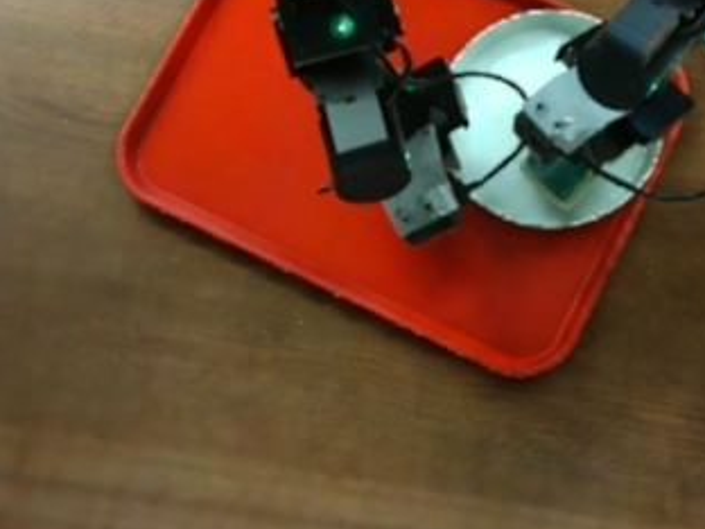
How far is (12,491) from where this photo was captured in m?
1.615

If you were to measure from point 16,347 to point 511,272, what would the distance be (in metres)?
0.400

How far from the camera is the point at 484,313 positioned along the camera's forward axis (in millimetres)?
1611

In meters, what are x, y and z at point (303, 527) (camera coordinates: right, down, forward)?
(-0.037, 0.203, 1.586)

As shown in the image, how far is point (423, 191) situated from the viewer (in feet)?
4.982

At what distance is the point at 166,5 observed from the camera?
5.591 ft

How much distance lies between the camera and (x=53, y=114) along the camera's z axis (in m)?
1.690

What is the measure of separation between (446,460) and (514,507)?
0.064 m

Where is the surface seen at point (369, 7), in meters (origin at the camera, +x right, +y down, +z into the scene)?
(0.012, -0.177, 1.394)

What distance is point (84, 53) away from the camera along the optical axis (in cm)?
170.0

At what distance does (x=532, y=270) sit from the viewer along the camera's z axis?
5.300 feet

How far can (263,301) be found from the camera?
163.3 cm

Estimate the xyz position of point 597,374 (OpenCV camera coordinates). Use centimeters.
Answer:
(19.3, 8.6, 159.3)

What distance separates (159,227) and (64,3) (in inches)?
8.51

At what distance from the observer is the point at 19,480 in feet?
5.304
